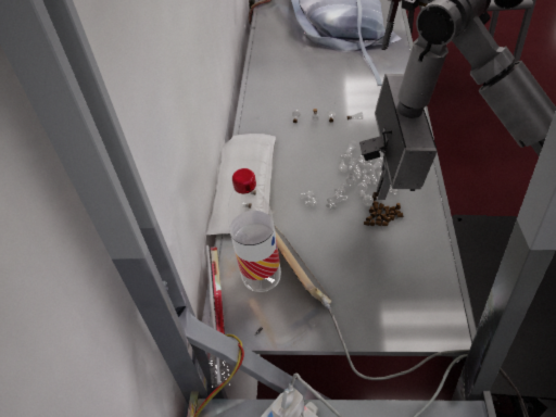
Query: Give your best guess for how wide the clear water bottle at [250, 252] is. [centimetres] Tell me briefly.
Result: Roughly 6.3 centimetres.
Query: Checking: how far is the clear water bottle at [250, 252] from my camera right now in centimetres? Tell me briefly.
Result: It's 75.9 centimetres away.
